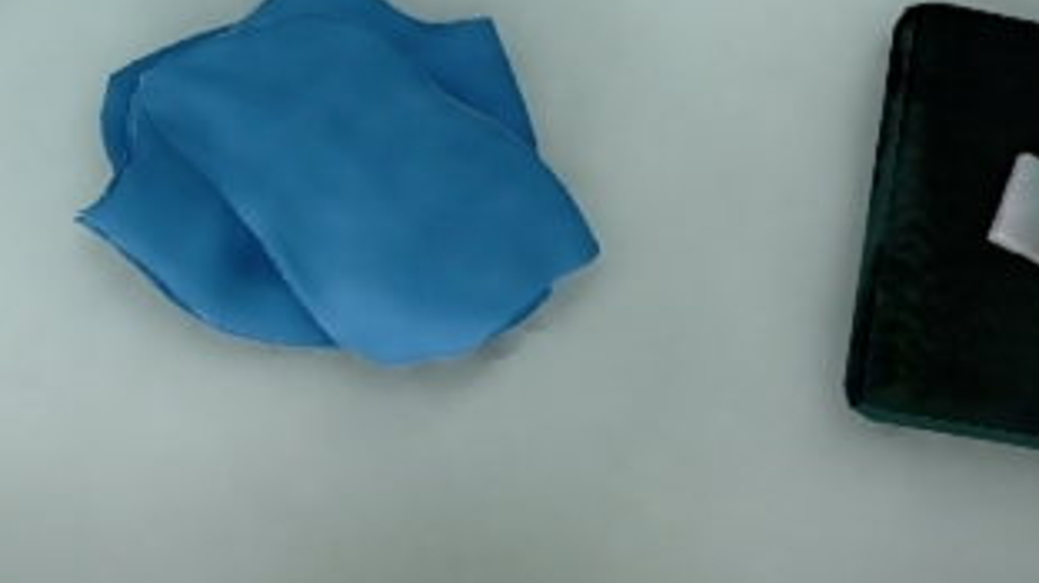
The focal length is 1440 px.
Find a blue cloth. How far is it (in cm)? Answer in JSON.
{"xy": [351, 104], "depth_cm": 33.3}
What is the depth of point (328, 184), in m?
0.330
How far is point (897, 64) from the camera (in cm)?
36.1
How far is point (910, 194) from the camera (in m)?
0.354
